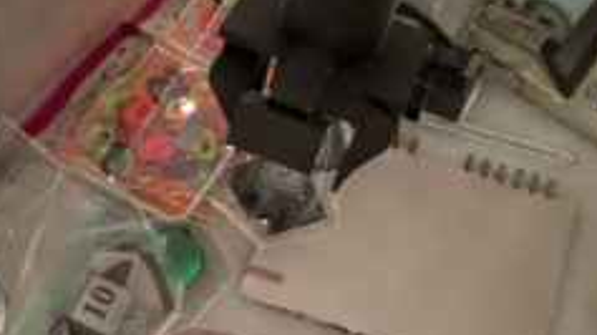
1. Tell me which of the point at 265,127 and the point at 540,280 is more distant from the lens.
the point at 540,280
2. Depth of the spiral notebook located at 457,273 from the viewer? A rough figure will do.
63 cm
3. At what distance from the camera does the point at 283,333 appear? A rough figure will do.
61 cm
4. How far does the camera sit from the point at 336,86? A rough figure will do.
48 cm
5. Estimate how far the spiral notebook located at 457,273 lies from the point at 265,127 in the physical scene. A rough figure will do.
26 cm
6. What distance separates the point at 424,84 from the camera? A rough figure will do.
67 cm
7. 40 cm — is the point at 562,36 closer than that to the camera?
no
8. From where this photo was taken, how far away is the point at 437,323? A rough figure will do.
62 cm
